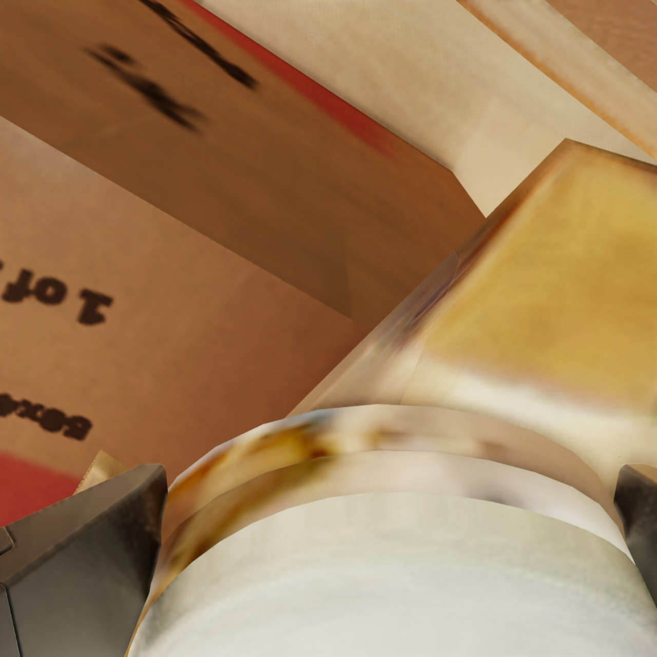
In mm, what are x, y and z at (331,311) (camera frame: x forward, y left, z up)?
(236, -1, 5)

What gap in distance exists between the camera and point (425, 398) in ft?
0.48

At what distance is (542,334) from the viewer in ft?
0.46

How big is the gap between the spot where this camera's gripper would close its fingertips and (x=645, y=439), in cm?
5.4

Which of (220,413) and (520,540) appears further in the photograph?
(220,413)

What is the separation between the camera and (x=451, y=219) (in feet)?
1.72

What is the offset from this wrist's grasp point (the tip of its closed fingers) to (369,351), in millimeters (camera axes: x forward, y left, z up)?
(8, 3, 22)

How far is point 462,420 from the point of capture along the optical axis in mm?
125

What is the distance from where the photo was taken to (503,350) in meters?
0.14

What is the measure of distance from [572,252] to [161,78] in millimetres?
285

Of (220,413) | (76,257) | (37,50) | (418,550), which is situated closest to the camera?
(418,550)

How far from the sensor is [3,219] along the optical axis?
0.727 feet

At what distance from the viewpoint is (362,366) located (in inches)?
5.60

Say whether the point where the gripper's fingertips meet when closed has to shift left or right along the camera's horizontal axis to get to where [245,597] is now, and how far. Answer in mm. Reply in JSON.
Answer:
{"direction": "left", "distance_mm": 22}

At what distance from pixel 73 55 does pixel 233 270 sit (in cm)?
14.3

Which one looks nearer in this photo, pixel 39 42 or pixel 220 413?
pixel 220 413

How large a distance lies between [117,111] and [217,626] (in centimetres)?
22.1

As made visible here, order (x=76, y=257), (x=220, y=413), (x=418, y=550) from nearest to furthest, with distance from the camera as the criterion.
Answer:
(x=418, y=550), (x=76, y=257), (x=220, y=413)

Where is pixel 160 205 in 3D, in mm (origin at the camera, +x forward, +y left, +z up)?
(225, 50, 36)

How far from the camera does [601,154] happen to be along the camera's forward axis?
0.13 meters

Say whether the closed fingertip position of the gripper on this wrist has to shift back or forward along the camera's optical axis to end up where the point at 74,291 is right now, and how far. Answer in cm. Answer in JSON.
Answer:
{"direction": "forward", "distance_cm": 9.8}

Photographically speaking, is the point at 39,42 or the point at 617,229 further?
the point at 39,42

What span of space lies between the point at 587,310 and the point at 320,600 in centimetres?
7.2

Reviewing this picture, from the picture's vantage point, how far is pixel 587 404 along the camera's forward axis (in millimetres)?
146

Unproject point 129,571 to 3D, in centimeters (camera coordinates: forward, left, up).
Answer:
(11.1, 2.9, -3.5)

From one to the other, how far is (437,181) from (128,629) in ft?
1.92

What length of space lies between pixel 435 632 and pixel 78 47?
0.30 metres
